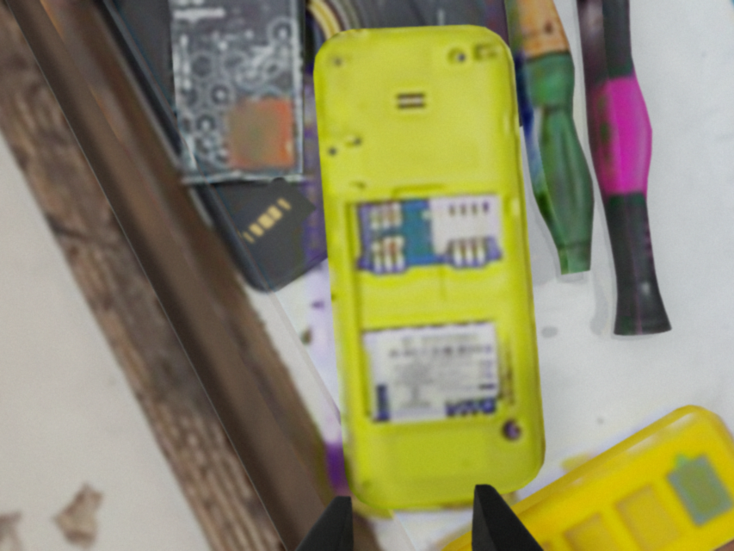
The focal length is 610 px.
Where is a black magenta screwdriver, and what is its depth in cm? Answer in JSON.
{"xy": [622, 149], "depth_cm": 14.0}
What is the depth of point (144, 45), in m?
0.157
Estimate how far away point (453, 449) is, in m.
0.141
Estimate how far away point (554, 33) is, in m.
0.140
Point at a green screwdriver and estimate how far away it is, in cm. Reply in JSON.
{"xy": [564, 181], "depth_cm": 13.9}
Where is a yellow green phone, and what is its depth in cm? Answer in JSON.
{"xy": [452, 258], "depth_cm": 14.1}
